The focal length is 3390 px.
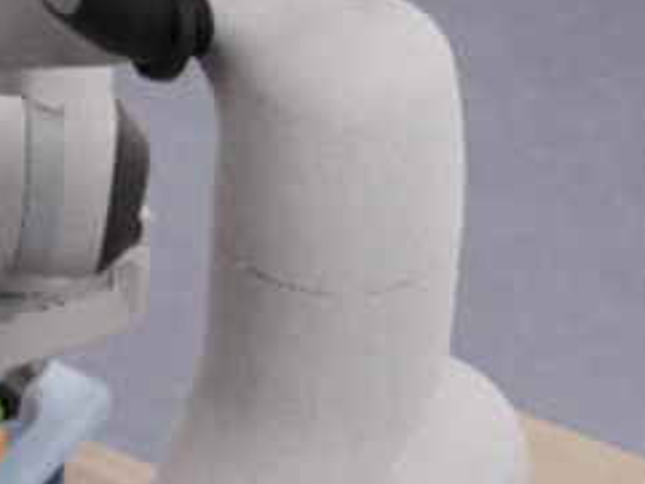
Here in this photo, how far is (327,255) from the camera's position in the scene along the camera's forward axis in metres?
1.43

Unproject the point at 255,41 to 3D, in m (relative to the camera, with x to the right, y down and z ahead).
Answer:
(-0.028, -0.084, 1.418)

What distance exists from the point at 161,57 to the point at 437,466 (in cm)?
27.3

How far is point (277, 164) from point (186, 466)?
0.17 meters

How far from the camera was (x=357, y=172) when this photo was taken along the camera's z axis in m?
1.41

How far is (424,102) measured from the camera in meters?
1.41

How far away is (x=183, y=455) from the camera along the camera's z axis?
5.008 feet

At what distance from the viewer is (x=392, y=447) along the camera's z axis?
1.51 metres

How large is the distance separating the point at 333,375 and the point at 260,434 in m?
0.05

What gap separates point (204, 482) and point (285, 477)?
4.0 cm

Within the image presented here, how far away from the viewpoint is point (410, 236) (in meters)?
1.44

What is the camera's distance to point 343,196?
1.42 m

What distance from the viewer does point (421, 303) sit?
4.807ft

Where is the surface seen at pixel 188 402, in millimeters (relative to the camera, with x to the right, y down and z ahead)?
(-61, 73, 1533)

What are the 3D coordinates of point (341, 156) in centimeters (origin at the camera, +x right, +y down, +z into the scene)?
(0.8, -3.5, 140.7)

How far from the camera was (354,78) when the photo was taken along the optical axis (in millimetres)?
1400
